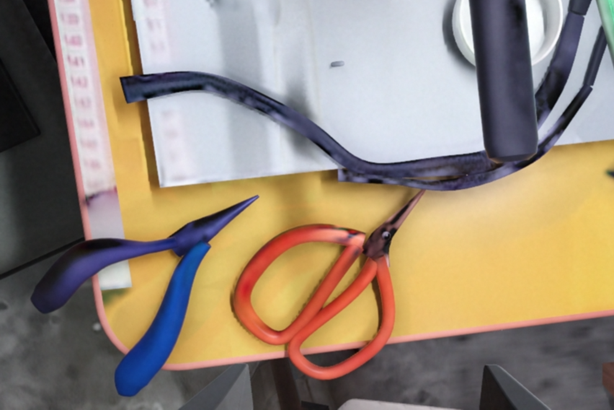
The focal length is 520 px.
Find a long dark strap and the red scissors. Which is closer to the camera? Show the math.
Long dark strap: pixel (150, 84), depth ≈ 24.2 cm
Red scissors: pixel (246, 314), depth ≈ 27.3 cm
Comparison: 24.2 < 27.3
Answer: long dark strap
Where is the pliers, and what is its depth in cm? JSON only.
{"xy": [193, 240], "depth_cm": 26.5}
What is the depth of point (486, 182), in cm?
26.9
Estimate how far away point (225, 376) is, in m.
0.10
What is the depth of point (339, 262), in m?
0.28
